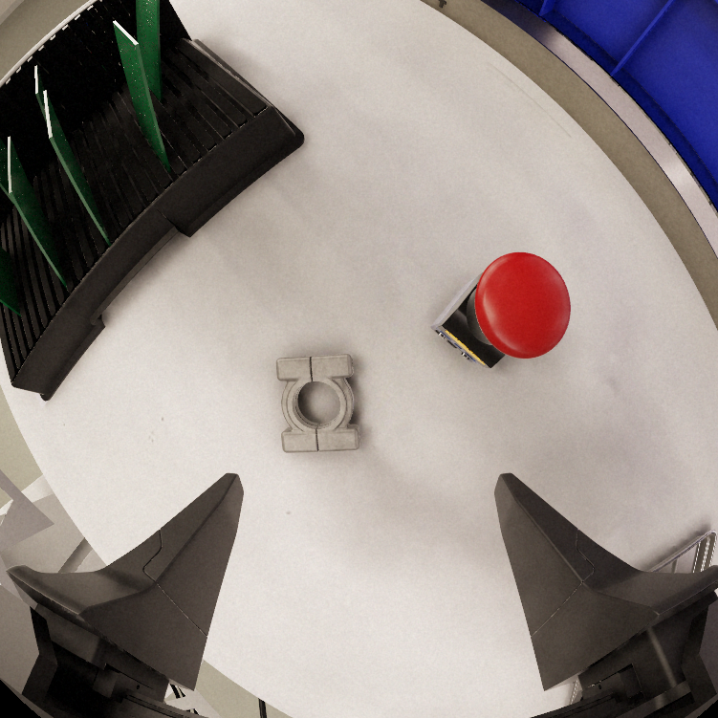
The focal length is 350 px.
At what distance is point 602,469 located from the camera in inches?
7.21

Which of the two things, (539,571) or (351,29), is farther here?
(351,29)

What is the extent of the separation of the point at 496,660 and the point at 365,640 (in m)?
0.11

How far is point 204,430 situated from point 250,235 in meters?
0.11

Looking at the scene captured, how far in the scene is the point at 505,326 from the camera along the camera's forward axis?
0.11 meters

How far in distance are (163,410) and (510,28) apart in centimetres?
34.1

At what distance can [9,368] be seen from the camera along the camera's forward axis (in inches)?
6.16

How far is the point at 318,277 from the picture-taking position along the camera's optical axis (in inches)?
7.26

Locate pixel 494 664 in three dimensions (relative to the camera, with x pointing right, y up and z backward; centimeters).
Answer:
(10.0, -24.0, -18.8)

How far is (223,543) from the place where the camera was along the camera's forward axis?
0.310 ft

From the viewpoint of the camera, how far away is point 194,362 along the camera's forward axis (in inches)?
7.37

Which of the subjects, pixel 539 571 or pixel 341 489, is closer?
pixel 539 571

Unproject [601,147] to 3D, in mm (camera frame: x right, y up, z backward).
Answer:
(173, 145, -176)

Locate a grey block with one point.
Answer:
(337, 438)

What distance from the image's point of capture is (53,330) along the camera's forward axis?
0.514 ft

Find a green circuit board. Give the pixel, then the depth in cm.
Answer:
(82, 195), 11.7 cm

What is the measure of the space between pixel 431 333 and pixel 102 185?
22.2 cm

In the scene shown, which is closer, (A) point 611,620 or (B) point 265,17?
(A) point 611,620

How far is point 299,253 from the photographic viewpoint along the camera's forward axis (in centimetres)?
18.4
